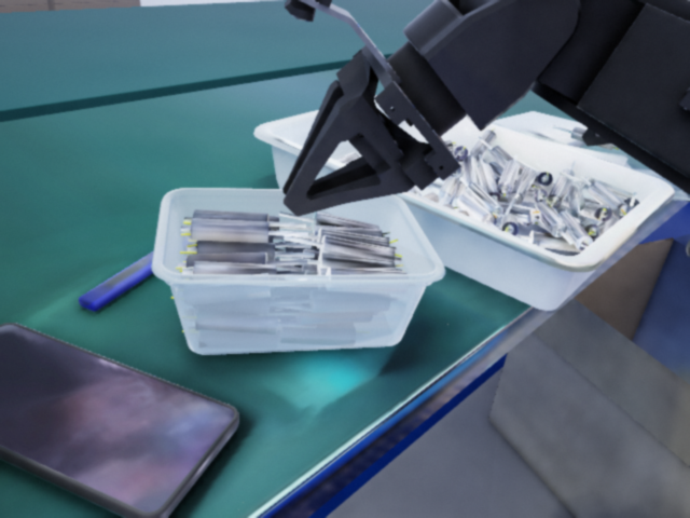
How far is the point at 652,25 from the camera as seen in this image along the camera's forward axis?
317 millimetres

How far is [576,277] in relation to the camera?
1.553 feet

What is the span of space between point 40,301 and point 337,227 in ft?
0.711

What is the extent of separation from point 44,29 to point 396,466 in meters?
1.114

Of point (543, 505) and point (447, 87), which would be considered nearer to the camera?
point (447, 87)

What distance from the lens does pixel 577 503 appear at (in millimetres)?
1203

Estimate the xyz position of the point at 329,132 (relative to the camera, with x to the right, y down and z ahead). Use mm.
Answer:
(-9, -73, 351)

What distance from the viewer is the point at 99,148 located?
683 mm

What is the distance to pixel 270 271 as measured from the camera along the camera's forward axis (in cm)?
37.8

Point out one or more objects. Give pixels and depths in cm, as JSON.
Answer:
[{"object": "blue handled knife", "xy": [94, 301], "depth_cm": 42.2}, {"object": "heaped steel cylinder", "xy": [596, 192], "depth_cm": 56.9}, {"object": "metal cylinder", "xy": [257, 232], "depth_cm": 40.1}]

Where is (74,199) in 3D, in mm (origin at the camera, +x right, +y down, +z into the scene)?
(-253, -56, 571)

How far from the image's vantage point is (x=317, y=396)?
14.71 inches

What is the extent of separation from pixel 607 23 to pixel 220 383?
11.97 inches

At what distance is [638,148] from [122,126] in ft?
2.011

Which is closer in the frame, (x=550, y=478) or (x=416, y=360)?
(x=416, y=360)

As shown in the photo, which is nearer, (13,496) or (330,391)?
(13,496)

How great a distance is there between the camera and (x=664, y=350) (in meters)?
1.463

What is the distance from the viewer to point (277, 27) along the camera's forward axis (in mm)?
1405
